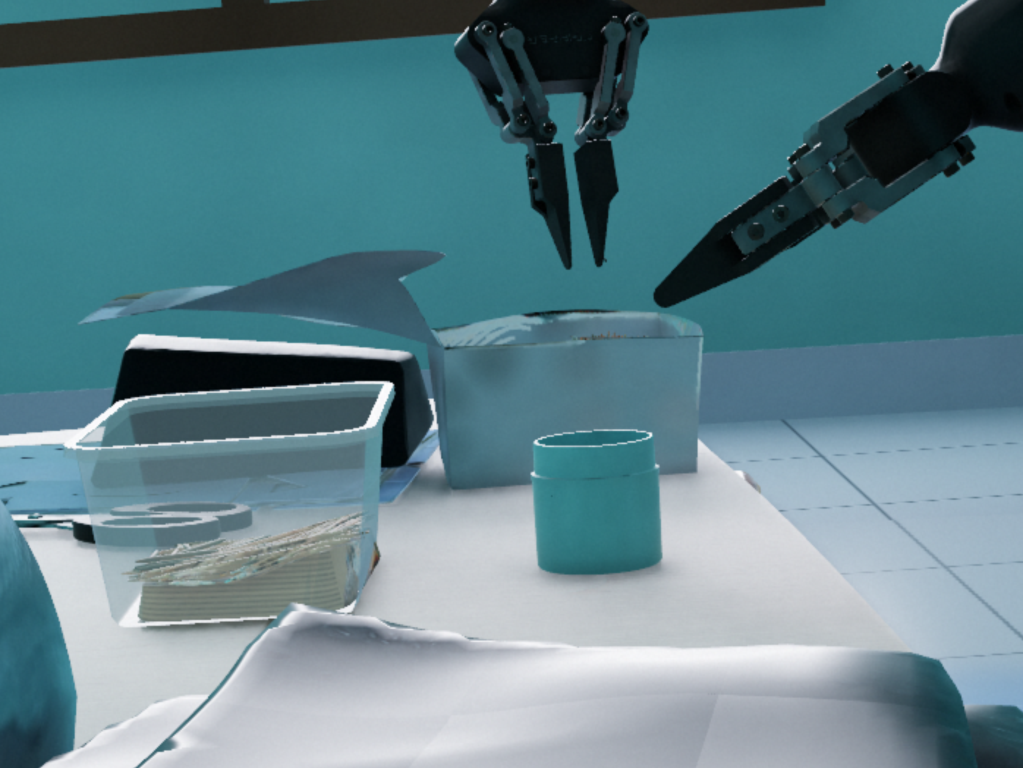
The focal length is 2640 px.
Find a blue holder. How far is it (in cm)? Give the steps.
Pixel: (597, 481)
Edges: (533, 504), (659, 499)
Apparent size = √((659 − 533)² + (504 − 499)²) = 126 px
Real size ≈ 5.1 cm
Distance = focal length × real size ÷ apparent size = 2640 × 5.1 ÷ 126 = 106.9 cm
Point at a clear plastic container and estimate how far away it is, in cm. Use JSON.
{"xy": [258, 496], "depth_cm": 99.5}
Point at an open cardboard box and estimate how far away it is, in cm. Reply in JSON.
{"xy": [548, 375], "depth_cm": 129.6}
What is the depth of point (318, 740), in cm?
64.6
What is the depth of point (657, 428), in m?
1.303
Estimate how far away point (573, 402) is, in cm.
129.9
